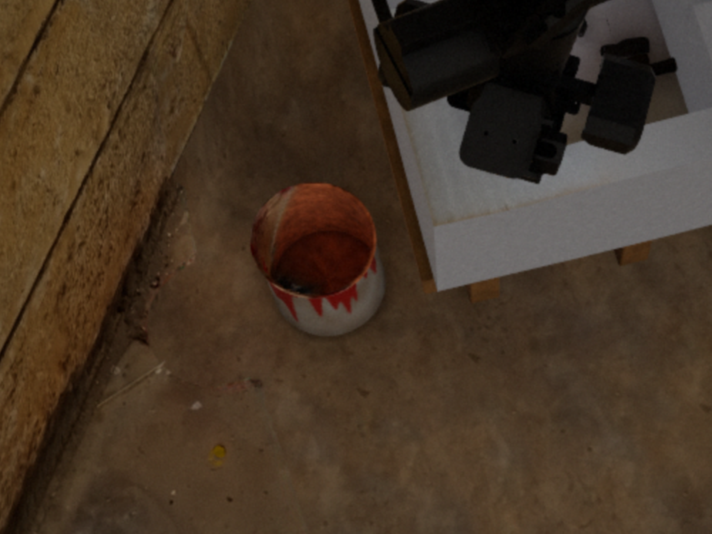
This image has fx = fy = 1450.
> So how far away from us is the spot at pixel (550, 279) in this picture?
1.61 meters.
> What is the depth value of the spot at pixel (687, 423)?
1.54 meters.
> The spot at pixel (289, 84) and the spot at pixel (443, 13): which of them is farther from the lens?
The spot at pixel (289, 84).
> What depth does the camera see the spot at pixel (484, 252) at?
1.17 meters.
> Q: distance between the spot at pixel (443, 13) and the spot at pixel (380, 524)?
0.79 meters.
> depth from camera for the spot at pixel (380, 524)
1.54 meters.
> camera to the spot at pixel (687, 59) distance pls
1.19 meters.
